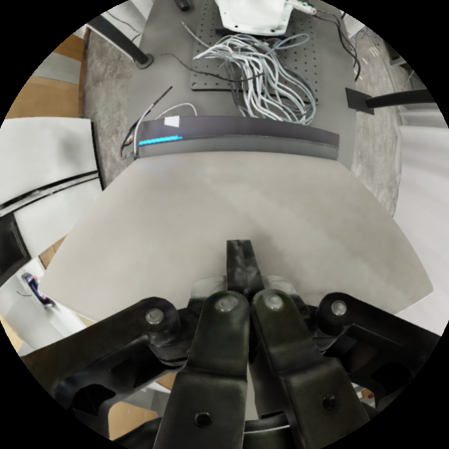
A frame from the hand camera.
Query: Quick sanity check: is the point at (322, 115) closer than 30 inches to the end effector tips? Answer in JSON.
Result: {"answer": true}
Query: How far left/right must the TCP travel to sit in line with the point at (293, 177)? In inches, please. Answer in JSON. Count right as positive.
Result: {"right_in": 2.8}
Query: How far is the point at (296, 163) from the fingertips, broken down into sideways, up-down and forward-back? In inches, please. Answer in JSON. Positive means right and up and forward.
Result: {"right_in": 3.5, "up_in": 2.0, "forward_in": 5.7}
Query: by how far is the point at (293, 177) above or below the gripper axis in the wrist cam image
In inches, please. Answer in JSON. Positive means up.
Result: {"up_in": 1.3}
